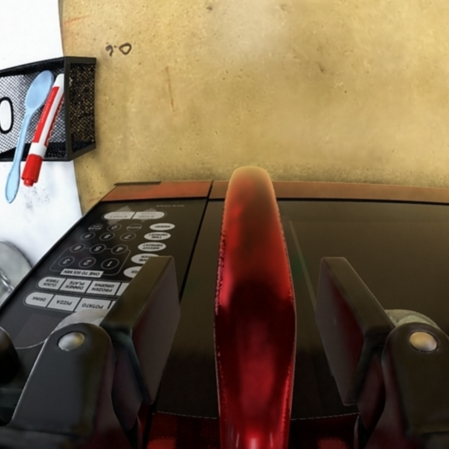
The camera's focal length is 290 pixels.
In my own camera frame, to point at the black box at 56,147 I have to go up.
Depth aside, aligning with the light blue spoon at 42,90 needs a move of 222 millimeters left and 115 millimeters up.
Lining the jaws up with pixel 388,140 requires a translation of 157 millimeters right and 51 millimeters up.
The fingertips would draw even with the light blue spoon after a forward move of 189 millimeters.
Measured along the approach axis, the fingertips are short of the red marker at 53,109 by 167 millimeters.
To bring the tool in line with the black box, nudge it left.
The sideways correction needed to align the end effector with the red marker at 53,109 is 188 millimeters left.
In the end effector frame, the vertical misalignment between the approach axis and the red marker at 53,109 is 87 millimeters up.
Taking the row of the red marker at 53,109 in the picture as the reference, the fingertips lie below it.
